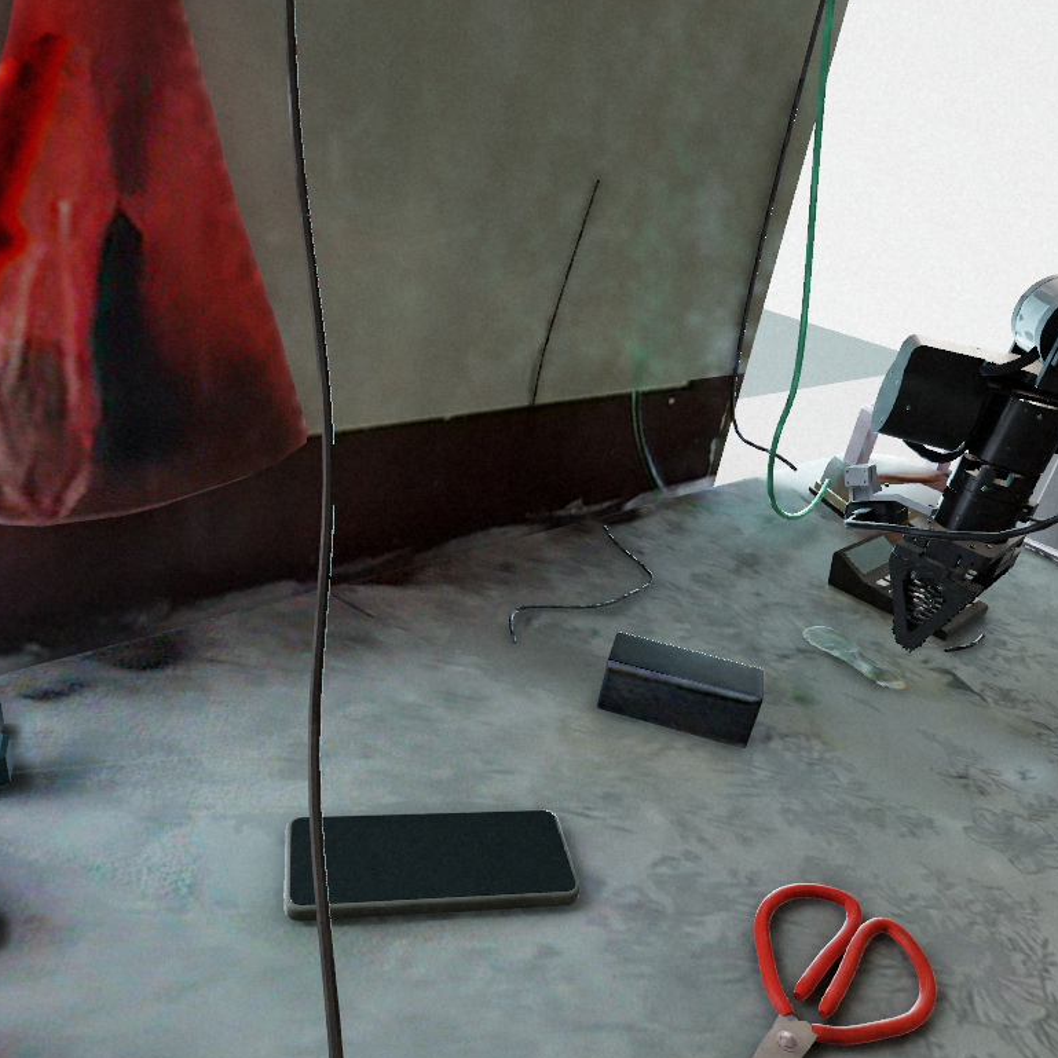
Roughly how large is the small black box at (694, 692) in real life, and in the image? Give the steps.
Actual size ≈ 12.3 cm
Opposite edges: (605, 668), (759, 710)
Size in the image = √((759 - 605)² + (710 - 668)²) = 160 px
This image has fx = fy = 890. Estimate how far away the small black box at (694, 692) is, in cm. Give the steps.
Depth = focal length · actual size / size in the image = 890 · 12.3 / 160 = 68.4 cm
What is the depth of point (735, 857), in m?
0.608
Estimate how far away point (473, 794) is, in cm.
62.4
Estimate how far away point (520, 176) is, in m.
0.797
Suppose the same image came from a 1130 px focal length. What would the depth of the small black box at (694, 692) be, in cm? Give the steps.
Depth = focal length · actual size / size in the image = 1130 · 12.3 / 160 = 86.9 cm
